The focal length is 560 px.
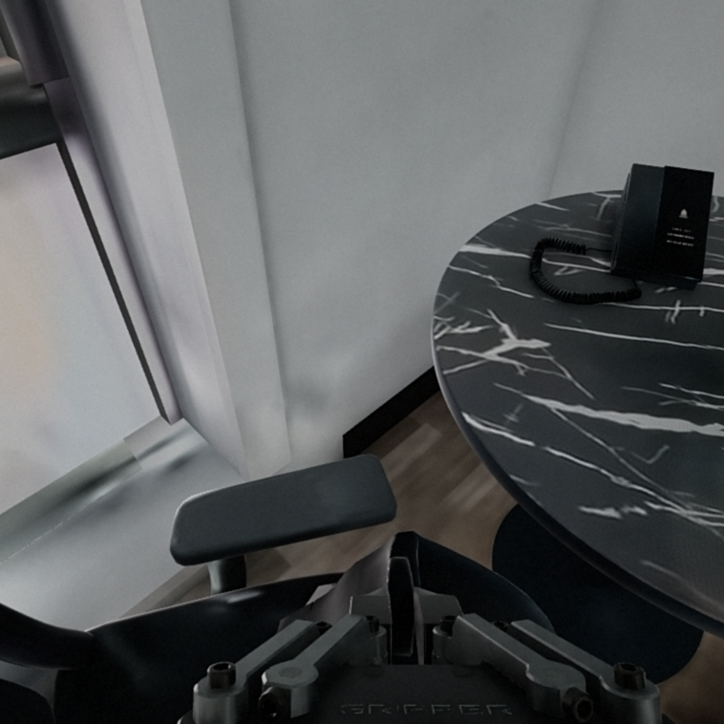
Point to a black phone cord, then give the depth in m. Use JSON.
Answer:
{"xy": [545, 287], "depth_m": 0.789}

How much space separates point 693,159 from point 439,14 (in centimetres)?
69.8

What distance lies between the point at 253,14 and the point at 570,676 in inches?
30.33

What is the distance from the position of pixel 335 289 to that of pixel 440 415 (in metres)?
0.64

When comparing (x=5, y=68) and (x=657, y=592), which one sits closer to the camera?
(x=657, y=592)

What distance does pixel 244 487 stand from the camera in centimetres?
66.7

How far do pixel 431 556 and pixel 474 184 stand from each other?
1125 millimetres

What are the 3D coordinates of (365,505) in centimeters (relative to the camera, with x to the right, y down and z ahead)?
(0.4, 16.6, 64.2)

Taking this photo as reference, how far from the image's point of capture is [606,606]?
1.16m

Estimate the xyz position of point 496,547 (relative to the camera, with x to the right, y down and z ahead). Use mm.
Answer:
(302, 418, 1256)

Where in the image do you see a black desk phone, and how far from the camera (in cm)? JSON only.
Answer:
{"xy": [688, 236], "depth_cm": 80.8}

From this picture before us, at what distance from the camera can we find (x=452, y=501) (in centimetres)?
137.7

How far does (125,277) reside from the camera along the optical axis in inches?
41.01

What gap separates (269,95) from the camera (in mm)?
754

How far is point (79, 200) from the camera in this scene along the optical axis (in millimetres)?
947

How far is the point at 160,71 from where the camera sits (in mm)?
627

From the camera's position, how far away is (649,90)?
1.23 metres

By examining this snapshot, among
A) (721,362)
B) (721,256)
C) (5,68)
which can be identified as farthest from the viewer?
(721,256)

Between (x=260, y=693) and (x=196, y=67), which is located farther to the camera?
(x=196, y=67)
